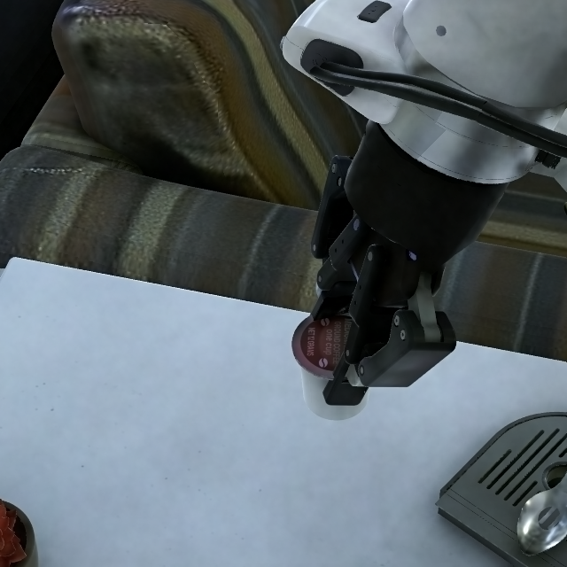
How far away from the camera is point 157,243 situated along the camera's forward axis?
46.67 inches

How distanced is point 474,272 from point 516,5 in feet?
1.69

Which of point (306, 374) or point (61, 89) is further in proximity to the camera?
point (61, 89)

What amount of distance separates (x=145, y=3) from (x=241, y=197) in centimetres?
16.9

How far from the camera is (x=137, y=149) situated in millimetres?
1244

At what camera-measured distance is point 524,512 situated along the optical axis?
0.93 metres

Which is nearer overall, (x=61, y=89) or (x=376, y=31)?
(x=376, y=31)

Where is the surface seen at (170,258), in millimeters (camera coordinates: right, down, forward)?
(-85, -19, 1181)

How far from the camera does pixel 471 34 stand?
2.242 ft

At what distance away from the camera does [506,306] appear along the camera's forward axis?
114.4 centimetres

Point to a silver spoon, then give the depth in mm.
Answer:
(527, 540), 914 mm

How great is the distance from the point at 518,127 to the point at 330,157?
2.349 feet

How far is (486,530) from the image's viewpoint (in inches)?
36.43

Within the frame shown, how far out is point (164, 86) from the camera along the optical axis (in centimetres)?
119.2

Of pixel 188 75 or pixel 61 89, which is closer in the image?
pixel 188 75

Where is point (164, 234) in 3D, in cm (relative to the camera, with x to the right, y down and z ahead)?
(-9.0, -3.7, 119.1)

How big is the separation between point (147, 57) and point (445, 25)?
51.6cm

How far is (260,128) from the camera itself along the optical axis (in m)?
1.26
